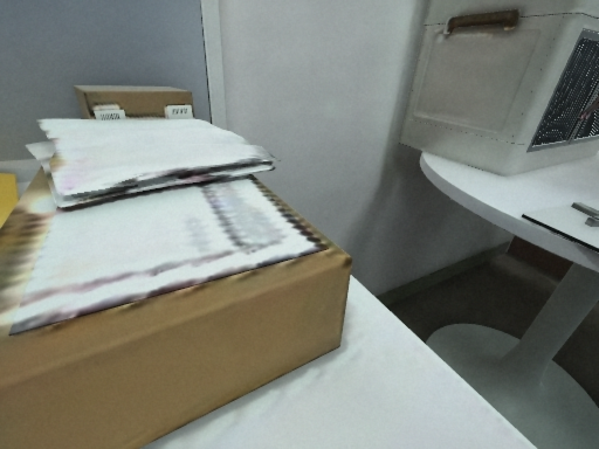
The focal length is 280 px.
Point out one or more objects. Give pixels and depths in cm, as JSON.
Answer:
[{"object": "small carton", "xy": [158, 99], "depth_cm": 36.5}]

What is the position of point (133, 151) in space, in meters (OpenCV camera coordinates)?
(-0.149, -0.066, 0.250)

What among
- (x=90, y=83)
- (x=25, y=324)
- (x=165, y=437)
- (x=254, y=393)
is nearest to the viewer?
(x=25, y=324)

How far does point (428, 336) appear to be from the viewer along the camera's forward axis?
1121 mm

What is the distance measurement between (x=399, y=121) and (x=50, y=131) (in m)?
0.756

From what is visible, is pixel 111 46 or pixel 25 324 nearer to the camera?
pixel 25 324

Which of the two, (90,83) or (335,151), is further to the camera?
(335,151)

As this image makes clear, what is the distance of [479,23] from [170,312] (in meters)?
0.725

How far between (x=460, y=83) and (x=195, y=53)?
1.763ft

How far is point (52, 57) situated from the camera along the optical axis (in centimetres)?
37.4

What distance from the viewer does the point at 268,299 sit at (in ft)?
0.452

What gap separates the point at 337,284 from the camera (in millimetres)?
162

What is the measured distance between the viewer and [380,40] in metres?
0.640

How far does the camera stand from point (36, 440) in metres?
0.107

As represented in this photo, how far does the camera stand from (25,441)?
0.105 metres

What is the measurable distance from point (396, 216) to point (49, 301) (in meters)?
0.973

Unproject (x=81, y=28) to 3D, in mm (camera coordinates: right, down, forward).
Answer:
(-294, -264, 375)

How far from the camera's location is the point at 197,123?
37.7cm
